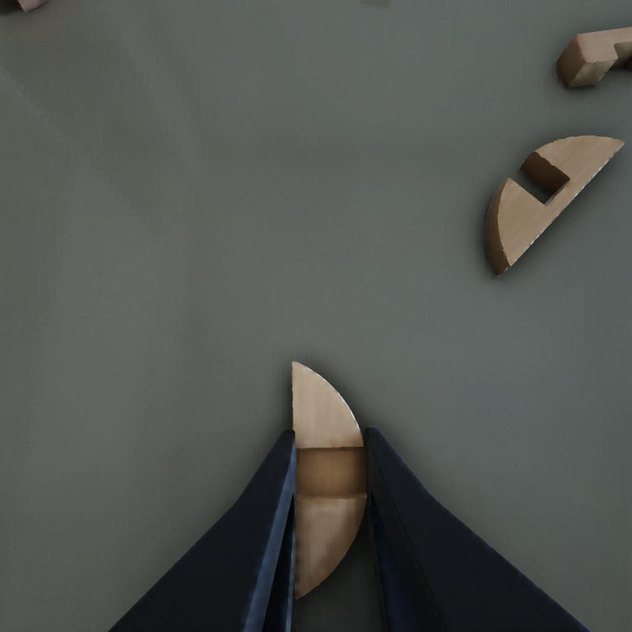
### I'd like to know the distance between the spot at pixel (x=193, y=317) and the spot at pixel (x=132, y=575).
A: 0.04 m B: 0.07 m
B

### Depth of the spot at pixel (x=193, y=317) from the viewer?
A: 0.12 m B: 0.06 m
A

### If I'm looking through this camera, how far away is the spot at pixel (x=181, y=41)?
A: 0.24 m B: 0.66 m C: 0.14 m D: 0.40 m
C

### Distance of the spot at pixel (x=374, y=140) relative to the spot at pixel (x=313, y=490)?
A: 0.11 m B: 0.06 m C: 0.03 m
A

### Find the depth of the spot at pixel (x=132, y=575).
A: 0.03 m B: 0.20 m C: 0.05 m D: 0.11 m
D

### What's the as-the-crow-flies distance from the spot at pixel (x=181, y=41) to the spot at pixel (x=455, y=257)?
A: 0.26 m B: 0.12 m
B

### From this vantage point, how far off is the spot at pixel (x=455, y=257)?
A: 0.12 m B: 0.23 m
A

